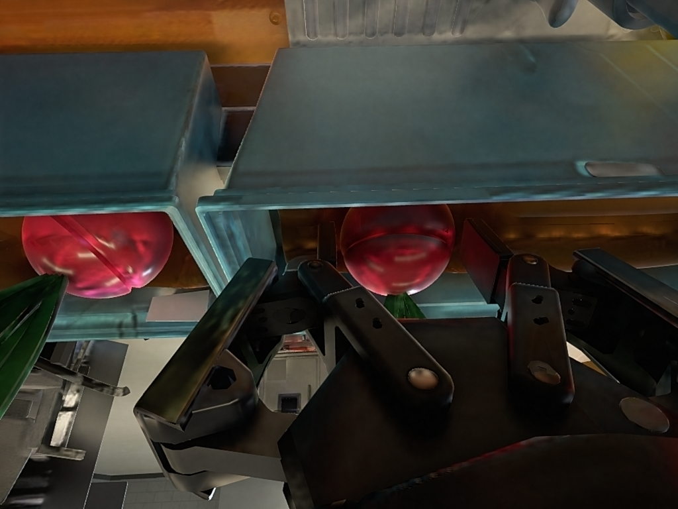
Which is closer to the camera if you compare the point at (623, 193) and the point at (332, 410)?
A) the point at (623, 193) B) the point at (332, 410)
B
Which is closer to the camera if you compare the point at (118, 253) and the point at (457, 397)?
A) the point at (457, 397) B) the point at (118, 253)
A
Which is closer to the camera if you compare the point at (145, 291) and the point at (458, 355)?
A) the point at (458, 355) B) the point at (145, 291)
A
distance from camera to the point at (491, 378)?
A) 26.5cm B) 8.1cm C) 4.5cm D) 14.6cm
B
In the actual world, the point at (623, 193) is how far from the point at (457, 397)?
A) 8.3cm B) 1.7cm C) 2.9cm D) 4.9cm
A
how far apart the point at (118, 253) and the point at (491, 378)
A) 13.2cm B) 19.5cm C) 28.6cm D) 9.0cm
A
